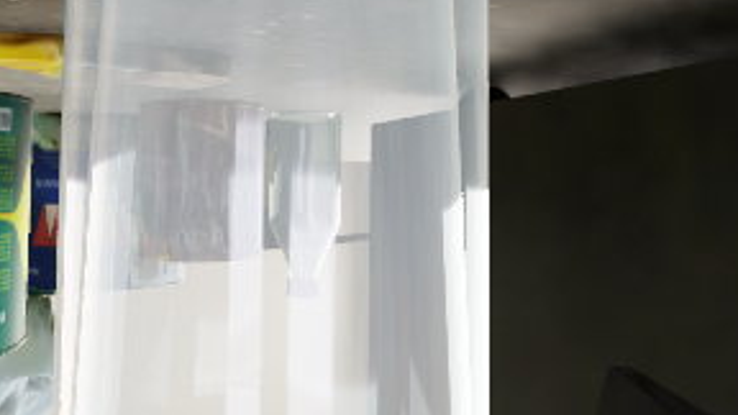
What's the z-distance of the point at (606, 336) from the camera?
From the viewpoint of this photo, the point at (606, 336) is 232mm away.
What's the z-distance of the point at (680, 190) from the camera?
From the viewpoint of this photo, the point at (680, 190) is 202mm away.
What's the z-distance of the point at (593, 195) from the camera?
From the viewpoint of this photo, the point at (593, 195) is 235mm away.
What's the z-distance of the point at (572, 29) from the camera?
From the viewpoint of this photo, the point at (572, 29) is 275mm away.
